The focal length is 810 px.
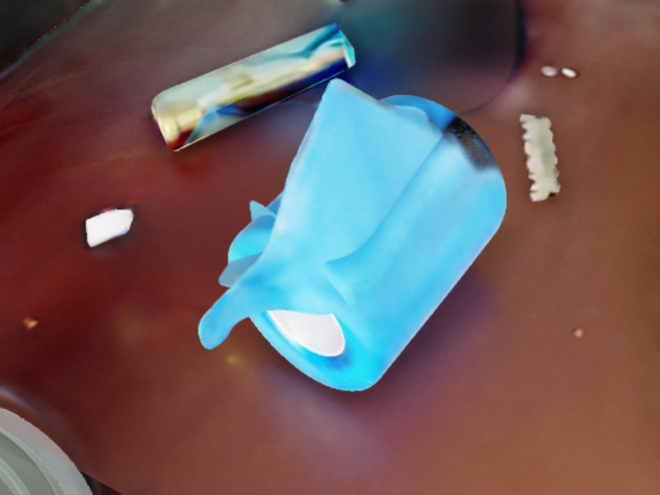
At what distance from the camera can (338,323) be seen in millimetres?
185

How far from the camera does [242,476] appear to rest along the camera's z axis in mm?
197

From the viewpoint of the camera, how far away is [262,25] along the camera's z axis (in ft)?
1.102

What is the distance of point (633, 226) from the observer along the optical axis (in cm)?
23.7

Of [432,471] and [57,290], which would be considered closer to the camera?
[432,471]

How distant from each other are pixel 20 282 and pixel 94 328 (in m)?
0.034

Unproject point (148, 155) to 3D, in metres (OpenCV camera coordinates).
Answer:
(-0.064, -0.032, 0.286)

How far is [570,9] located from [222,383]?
0.206 meters

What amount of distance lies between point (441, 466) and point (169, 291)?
9.7 centimetres

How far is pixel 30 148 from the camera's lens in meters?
0.297

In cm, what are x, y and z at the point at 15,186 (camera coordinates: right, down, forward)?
(-10.9, -2.1, 28.3)

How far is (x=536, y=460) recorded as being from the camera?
0.191m

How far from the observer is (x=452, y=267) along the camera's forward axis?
19.8 cm

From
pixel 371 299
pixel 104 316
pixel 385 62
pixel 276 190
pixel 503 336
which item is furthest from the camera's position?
pixel 385 62

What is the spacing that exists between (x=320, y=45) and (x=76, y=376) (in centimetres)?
14.9

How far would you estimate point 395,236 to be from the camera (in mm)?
184

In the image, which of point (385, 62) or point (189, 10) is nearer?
point (385, 62)
